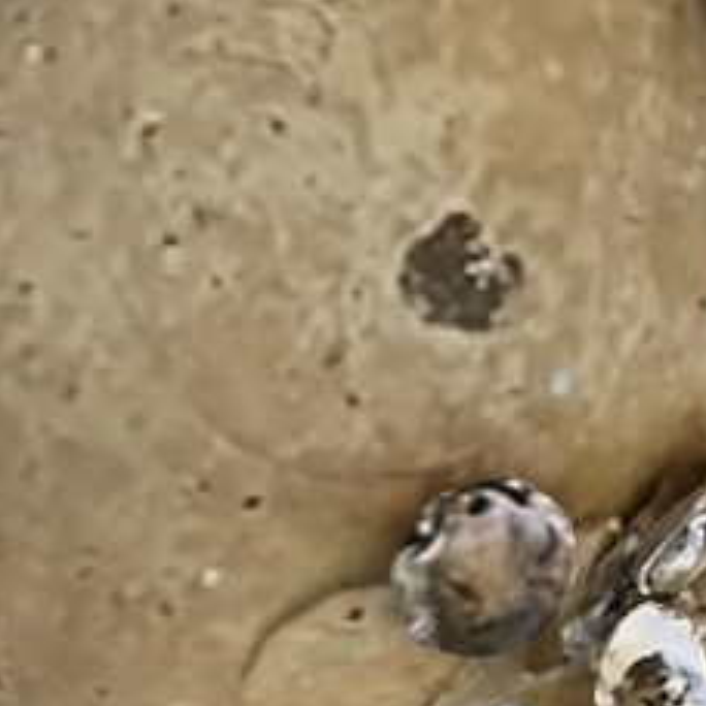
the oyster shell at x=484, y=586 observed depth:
181 millimeters
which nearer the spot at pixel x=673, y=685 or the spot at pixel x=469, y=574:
the spot at pixel x=469, y=574
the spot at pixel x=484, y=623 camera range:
182 millimeters
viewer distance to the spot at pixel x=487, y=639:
182 millimeters
